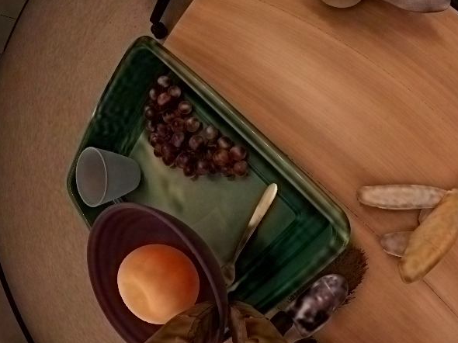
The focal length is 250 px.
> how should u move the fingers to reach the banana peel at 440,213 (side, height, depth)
right 20.3 cm, up 6.5 cm, forward 0.5 cm
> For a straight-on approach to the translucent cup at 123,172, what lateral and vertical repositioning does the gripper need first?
left 14.4 cm, up 9.7 cm
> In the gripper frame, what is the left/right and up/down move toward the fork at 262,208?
right 4.1 cm, up 5.8 cm
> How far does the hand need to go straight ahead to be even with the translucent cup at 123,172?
15.4 cm
